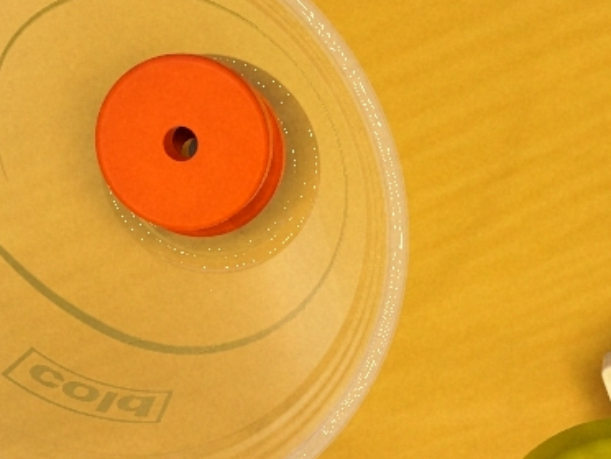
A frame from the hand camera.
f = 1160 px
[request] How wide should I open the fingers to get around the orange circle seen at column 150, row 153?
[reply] 3.8cm
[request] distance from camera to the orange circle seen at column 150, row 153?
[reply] 25.0cm
